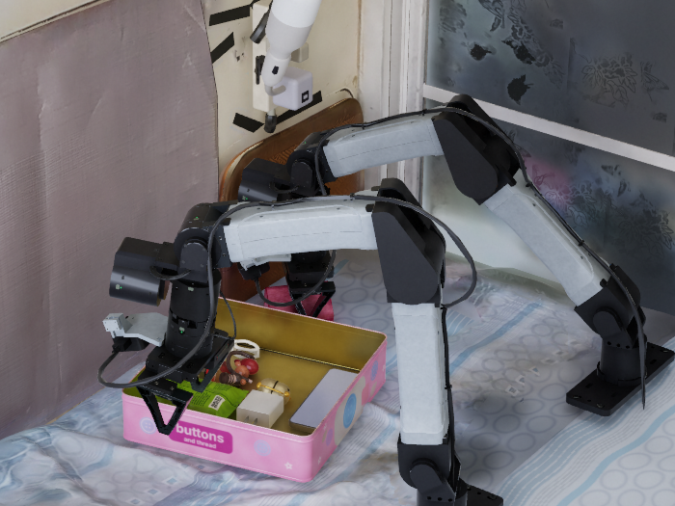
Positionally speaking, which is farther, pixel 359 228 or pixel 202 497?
pixel 202 497

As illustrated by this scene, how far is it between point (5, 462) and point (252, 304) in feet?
1.481

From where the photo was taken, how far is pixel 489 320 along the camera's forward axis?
3246mm

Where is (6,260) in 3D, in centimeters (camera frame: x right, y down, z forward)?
(-42.5, 1.0, 285.1)

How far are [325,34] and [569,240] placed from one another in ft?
1.821

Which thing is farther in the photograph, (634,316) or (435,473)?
(634,316)

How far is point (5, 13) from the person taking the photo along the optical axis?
2.720m

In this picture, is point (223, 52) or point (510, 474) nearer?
point (510, 474)

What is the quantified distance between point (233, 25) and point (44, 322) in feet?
1.665

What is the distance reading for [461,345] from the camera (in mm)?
3180

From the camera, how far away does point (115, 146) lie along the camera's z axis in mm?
2970

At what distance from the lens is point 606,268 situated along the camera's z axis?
3009mm

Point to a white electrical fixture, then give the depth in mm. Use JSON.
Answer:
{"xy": [282, 84], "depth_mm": 3173}

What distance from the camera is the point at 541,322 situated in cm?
323.8

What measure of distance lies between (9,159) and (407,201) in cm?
54.9

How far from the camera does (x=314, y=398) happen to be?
9.903 ft

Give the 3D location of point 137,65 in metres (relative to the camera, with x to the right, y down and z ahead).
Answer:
(-0.267, -0.251, 2.960)

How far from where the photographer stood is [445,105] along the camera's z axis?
3.018 m
